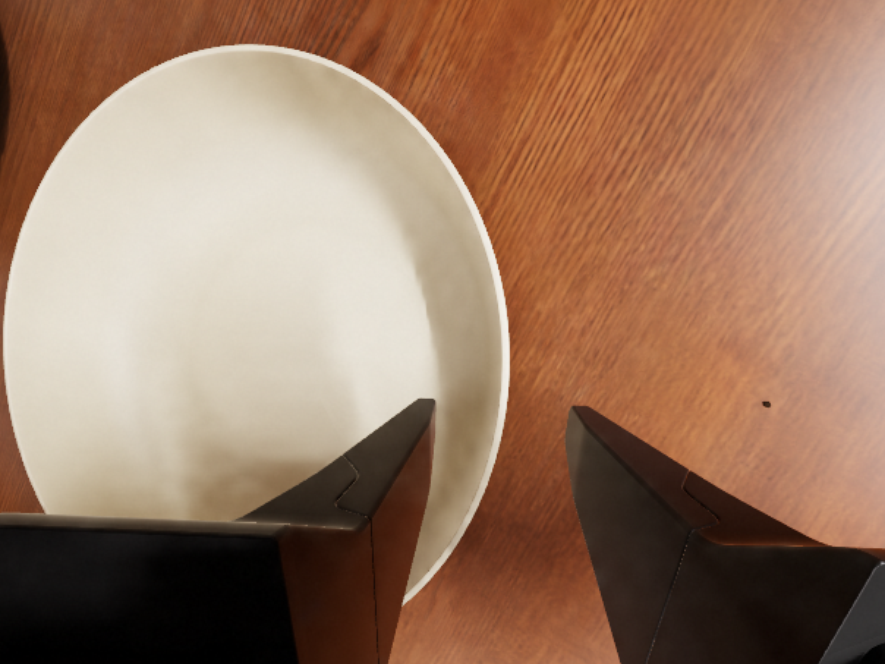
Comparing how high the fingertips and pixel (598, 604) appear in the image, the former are higher.
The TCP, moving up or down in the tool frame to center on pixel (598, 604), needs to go 4 in down.
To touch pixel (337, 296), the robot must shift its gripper 2 in to the left, 0 in up and 4 in forward.
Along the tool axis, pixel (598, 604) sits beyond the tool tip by 1 in.
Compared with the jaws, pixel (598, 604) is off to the right.
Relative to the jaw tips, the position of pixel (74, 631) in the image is lower.
